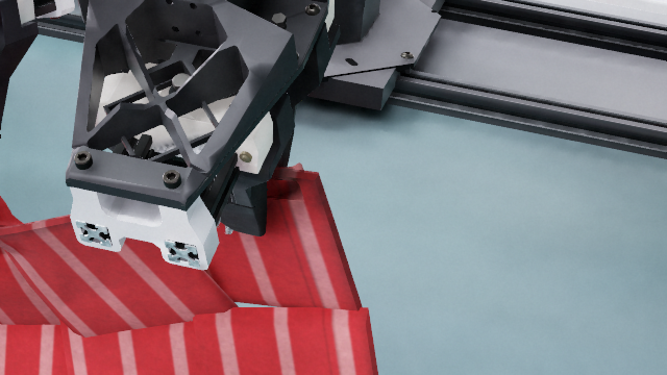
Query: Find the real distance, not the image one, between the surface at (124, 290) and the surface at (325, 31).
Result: 0.160 m
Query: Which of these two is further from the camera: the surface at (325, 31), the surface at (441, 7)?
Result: the surface at (441, 7)
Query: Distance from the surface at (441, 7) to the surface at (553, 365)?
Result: 0.453 m
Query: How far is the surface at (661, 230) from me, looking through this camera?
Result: 1.067 m
